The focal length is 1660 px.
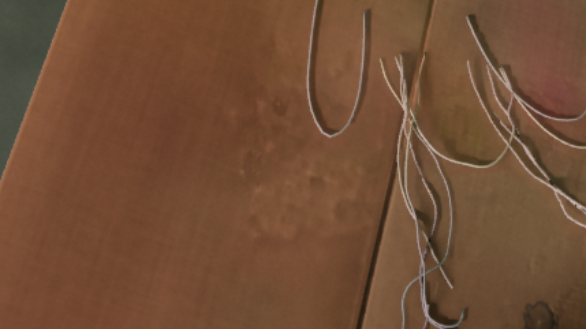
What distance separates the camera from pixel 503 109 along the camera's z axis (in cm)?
117.4

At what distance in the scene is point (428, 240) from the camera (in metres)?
1.103

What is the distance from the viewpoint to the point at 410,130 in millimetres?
1130

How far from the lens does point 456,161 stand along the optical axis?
44.84 inches
